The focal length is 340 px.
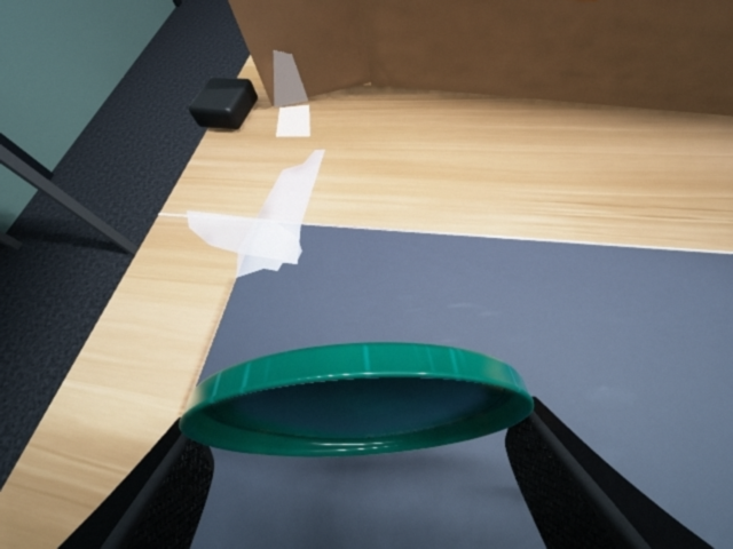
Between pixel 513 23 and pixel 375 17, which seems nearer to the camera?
pixel 513 23

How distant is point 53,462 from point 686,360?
354 millimetres

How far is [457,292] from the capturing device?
0.210 m

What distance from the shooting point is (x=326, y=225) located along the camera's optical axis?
249 mm

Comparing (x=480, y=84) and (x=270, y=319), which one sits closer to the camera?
(x=270, y=319)

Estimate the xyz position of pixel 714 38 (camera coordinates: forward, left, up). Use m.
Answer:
(0.214, -0.221, 0.150)

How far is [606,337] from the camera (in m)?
0.186

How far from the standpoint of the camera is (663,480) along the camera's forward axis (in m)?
0.153

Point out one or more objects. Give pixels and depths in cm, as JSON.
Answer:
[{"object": "power brick", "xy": [221, 106], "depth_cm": 29.9}, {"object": "green round disc", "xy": [376, 415], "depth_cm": 8.8}]

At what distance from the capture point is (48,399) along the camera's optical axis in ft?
3.252

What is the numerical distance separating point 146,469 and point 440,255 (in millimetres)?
187

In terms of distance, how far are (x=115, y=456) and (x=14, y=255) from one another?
5.404 feet

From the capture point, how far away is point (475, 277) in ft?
0.699

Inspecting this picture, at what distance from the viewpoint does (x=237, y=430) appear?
0.347 feet

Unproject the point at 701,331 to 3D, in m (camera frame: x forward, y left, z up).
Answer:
(0.181, -0.180, -0.031)

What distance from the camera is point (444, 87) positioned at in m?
0.298

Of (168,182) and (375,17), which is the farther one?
(168,182)

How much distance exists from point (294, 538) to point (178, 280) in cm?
17.9
